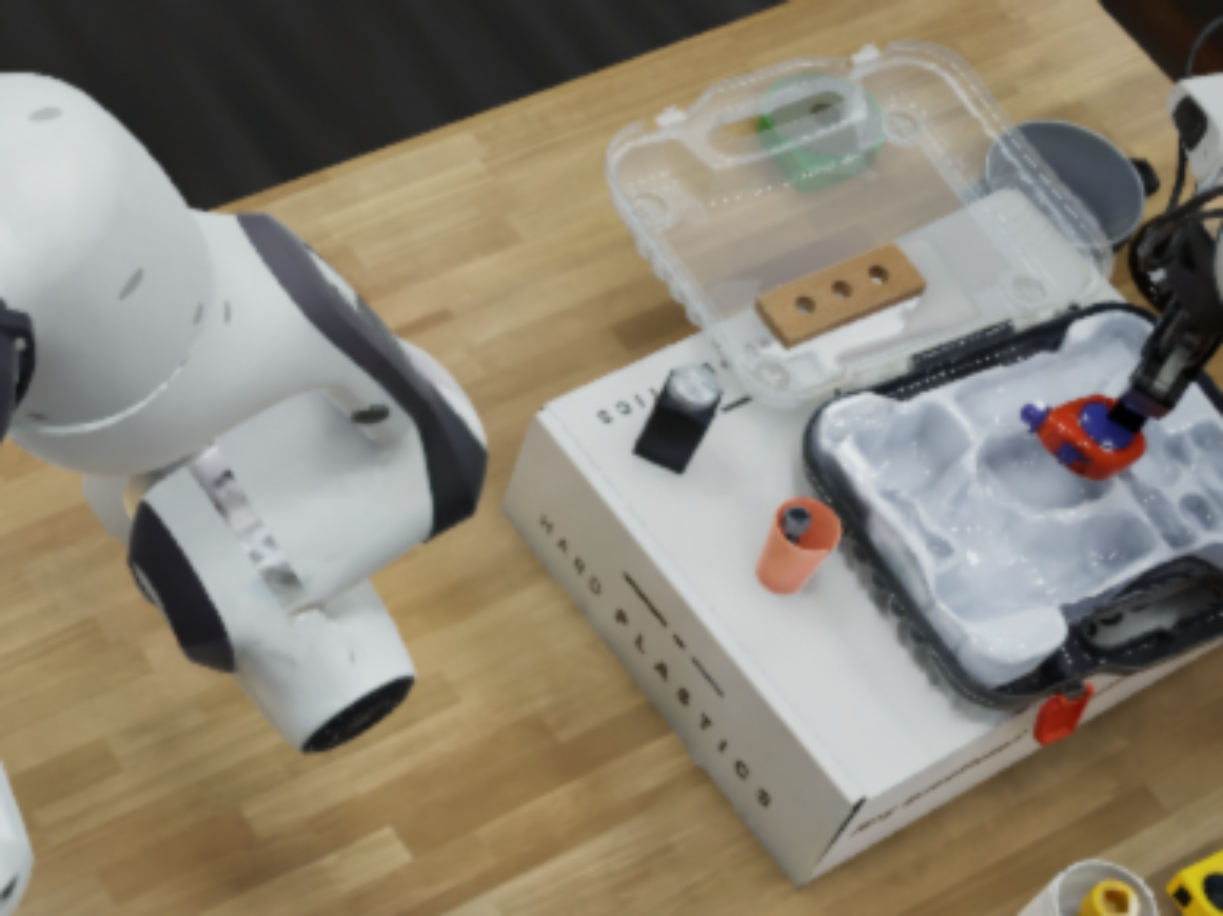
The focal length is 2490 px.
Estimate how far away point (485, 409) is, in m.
1.72
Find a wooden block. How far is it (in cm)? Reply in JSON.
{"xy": [775, 304], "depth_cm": 162.6}
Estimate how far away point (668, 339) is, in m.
1.77
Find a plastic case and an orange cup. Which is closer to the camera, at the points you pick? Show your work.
Plastic case: pixel (693, 181), depth ≈ 168.2 cm
Orange cup: pixel (801, 560), depth ≈ 148.7 cm
Comparison: 148.7 < 168.2
Closer to the camera: orange cup
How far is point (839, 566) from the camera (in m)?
1.54
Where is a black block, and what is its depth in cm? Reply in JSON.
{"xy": [674, 421], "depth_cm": 152.5}
